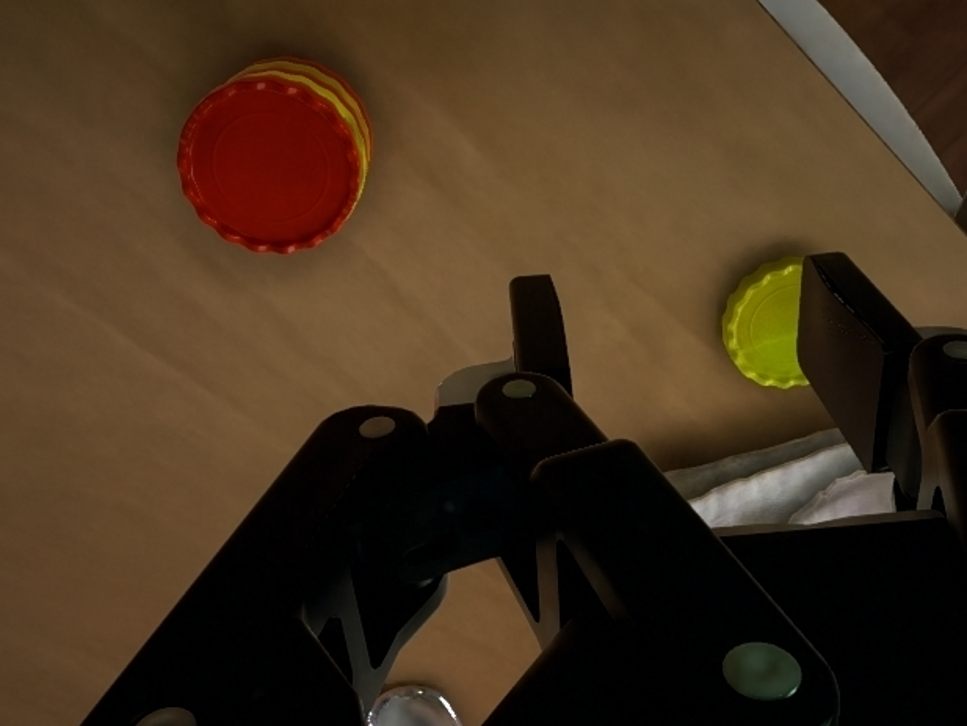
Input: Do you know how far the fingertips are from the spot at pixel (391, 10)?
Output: 8.3 cm
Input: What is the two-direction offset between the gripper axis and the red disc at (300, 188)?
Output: 6.6 cm left, 1.6 cm up
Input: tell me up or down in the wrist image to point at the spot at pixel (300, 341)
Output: down
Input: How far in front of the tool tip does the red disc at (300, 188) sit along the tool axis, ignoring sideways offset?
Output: 2.3 cm
